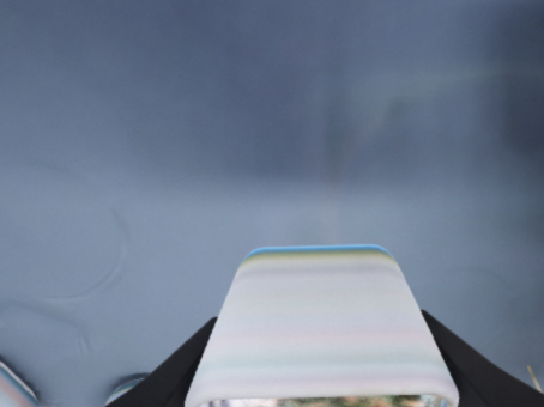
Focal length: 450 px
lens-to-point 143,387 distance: 7.7 centimeters
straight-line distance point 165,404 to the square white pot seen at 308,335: 2.8 centimeters
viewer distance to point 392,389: 7.3 centimeters
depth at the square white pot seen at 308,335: 8.4 centimeters
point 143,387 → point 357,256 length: 5.4 centimeters
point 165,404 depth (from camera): 7.1 centimeters
